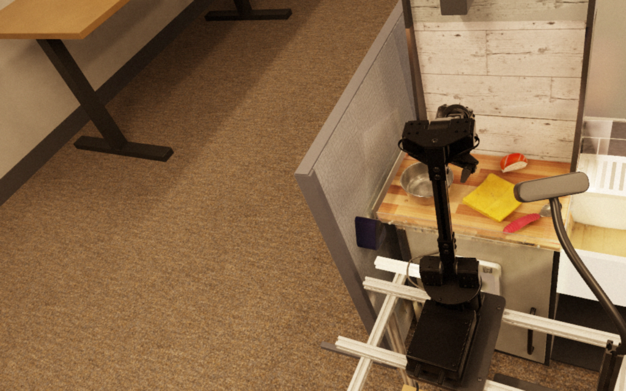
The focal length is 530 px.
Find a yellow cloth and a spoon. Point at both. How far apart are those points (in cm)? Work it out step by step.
Yellow cloth: pixel (491, 195), depth: about 116.5 cm
Spoon: pixel (518, 223), depth: about 108.8 cm
Offset across the image: about 6.7 cm
Depth offset = 116.5 - 108.8 = 7.7 cm
Total distance = sqrt(offset across the image^2 + depth offset^2) = sqrt(6.7^2 + 7.7^2) = 10.2 cm
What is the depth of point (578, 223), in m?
1.187
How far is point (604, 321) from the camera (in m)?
1.251
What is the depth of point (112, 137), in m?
2.597
